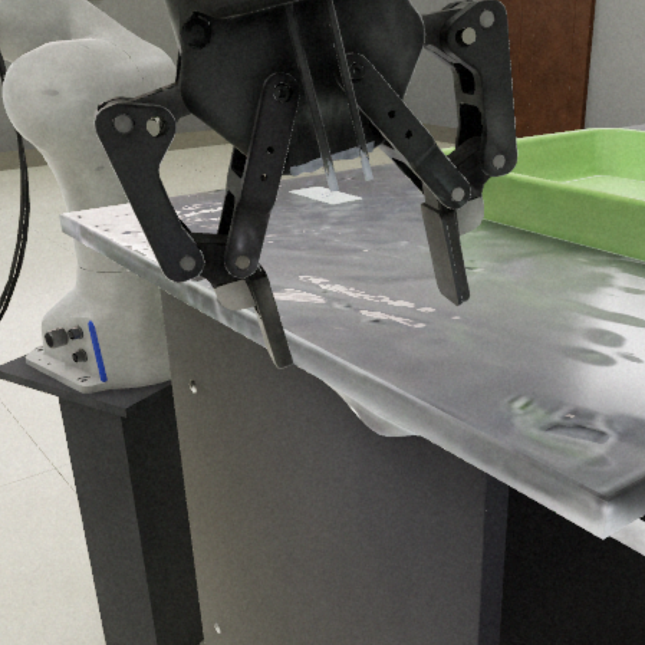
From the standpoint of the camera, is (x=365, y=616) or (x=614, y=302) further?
(x=365, y=616)

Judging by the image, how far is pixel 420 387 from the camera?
0.388m

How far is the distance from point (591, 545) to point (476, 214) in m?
0.452

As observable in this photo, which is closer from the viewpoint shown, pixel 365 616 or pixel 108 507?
pixel 365 616

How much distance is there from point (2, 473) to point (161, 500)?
78.4 centimetres

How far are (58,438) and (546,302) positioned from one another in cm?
159.1

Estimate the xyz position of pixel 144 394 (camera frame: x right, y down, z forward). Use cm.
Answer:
(-21.0, 8.5, 97.3)

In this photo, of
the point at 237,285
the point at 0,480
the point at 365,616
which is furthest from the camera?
the point at 0,480

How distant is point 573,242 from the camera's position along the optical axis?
61.0 cm

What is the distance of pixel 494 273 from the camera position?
1.806ft

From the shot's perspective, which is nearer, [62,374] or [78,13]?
[78,13]

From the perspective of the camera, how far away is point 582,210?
1.915 feet

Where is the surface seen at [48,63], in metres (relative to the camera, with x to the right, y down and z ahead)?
(-0.264, -0.249, 0.819)

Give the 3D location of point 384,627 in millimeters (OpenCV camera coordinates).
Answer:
(41, 203, 530)

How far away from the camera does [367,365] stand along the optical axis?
41.4cm

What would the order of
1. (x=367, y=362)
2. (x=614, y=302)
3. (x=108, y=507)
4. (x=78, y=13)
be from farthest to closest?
(x=108, y=507), (x=78, y=13), (x=614, y=302), (x=367, y=362)

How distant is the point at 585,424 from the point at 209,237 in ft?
0.592

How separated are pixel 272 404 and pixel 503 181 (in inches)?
9.93

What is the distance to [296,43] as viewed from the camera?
24.7 cm

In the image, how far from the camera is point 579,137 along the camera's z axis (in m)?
0.826

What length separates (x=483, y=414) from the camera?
1.177ft

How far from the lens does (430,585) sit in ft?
1.551

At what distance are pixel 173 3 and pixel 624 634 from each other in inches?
27.85
